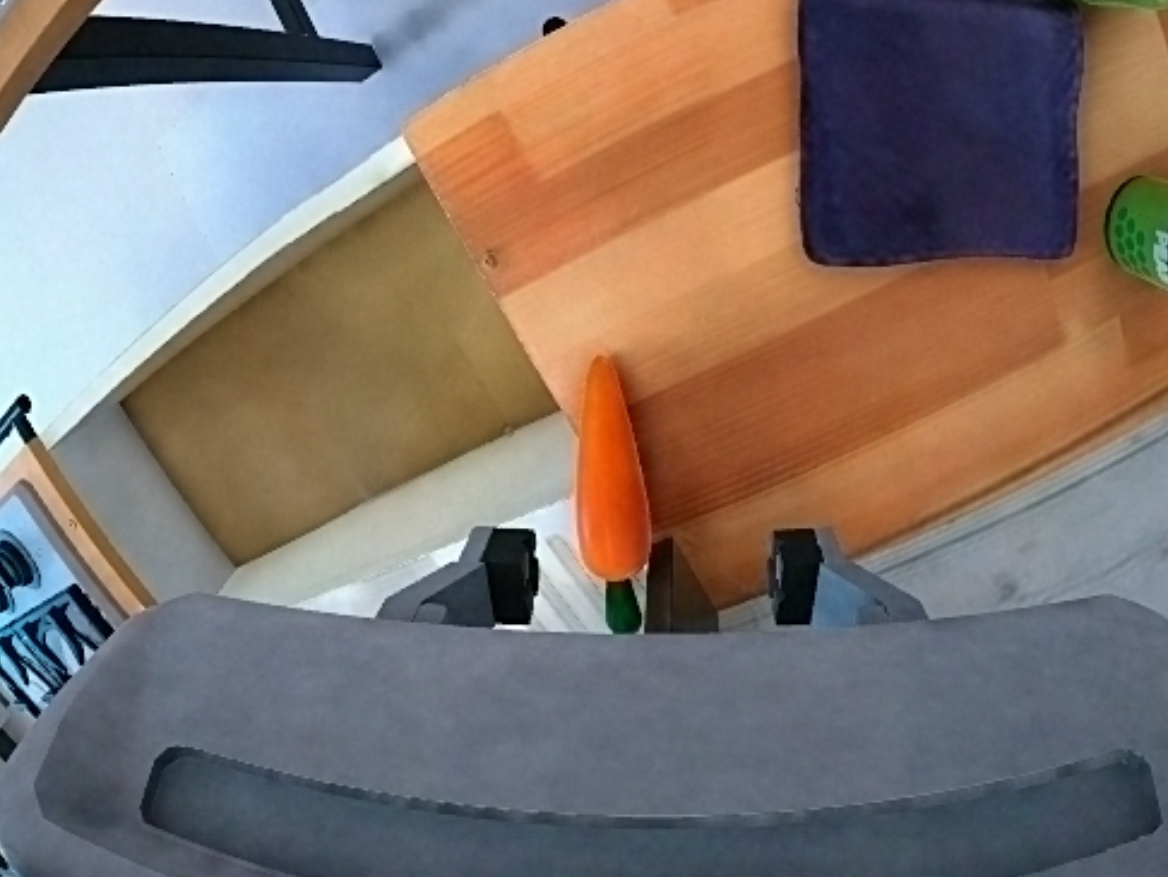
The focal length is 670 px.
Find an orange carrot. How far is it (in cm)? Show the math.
Location: (602, 532)
Edges: (574, 498), (646, 490)
Size in the image = √((646 - 574)² + (498 - 490)²) = 72 px
True size ≈ 2.7 cm
Distance from the camera = focal length · true size / size in the image = 670 · 2.7 / 72 = 25.1 cm
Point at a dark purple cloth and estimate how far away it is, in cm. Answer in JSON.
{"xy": [950, 174], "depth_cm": 21.5}
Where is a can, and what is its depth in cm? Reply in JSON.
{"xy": [1149, 219], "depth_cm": 19.6}
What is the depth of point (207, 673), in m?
0.085
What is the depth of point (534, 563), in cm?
15.5
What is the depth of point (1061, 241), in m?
0.221
